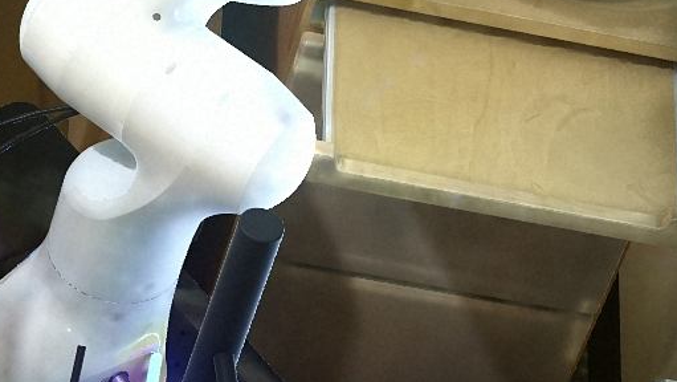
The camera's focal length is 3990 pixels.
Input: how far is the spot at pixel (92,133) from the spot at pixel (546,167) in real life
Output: About 0.43 m apart.
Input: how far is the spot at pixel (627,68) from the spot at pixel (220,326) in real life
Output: About 1.23 m apart.
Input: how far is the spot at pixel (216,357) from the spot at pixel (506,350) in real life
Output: About 1.44 m apart.
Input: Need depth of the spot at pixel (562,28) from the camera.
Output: Approximately 3.84 m.
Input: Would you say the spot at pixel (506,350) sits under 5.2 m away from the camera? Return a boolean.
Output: true
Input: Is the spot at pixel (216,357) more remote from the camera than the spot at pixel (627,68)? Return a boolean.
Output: false
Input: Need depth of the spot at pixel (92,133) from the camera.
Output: About 3.73 m from the camera.
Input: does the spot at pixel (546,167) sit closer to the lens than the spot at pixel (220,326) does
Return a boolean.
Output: false
